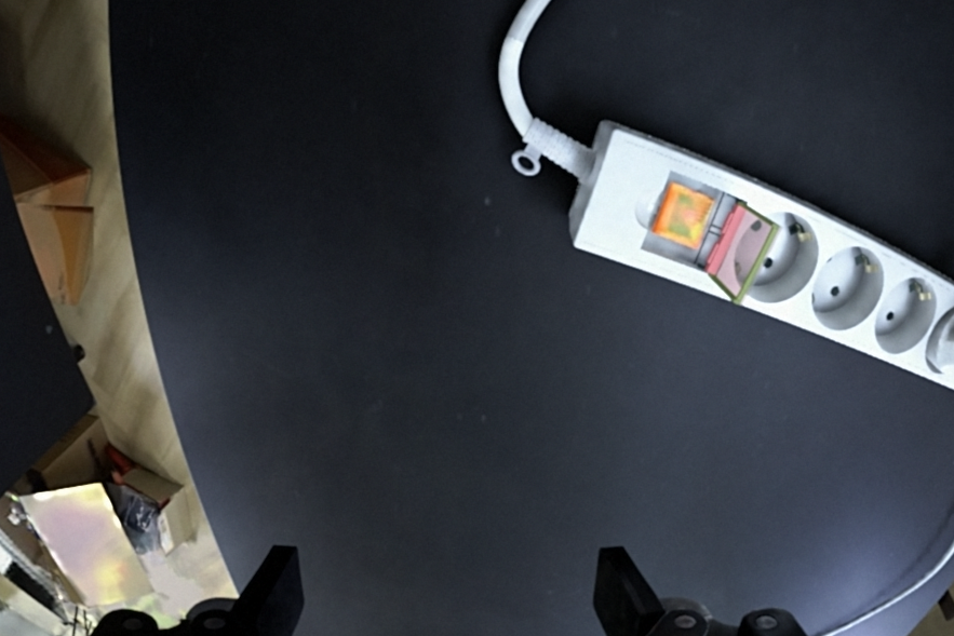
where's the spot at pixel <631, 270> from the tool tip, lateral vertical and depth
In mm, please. 87 mm to the right / 88 mm up / 95 mm forward.
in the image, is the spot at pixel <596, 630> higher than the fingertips No.
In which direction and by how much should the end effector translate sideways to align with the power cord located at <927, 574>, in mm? 401 mm to the right.
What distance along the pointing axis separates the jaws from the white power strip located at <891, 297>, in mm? 51 mm.
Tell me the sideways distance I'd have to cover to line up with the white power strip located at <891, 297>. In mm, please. 218 mm to the right.
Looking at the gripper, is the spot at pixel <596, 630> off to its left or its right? Right.
